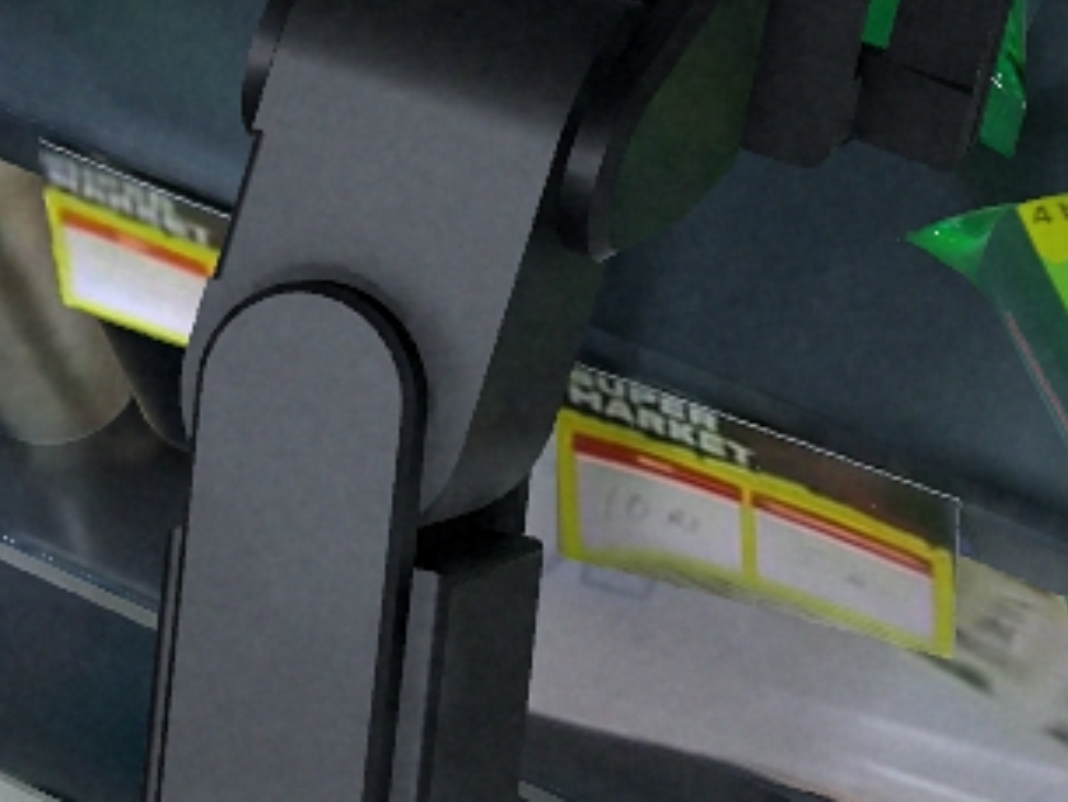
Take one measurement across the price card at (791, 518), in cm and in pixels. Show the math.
Actual span: about 10.2 cm
Edges: (557, 457), (955, 562)
Apparent span = sqrt((955 - 557)^2 + (562 - 457)^2) = 412 px
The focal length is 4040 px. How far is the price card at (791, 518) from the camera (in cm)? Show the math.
Distance from the camera = focal length * actual span / apparent span = 4040 * 10.2 / 412 = 100.0 cm
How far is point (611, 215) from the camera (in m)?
0.743
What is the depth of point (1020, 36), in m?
0.948
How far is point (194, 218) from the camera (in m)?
1.020
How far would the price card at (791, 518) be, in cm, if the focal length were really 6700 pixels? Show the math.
Distance from the camera = focal length * actual span / apparent span = 6700 * 10.2 / 412 = 165.9 cm
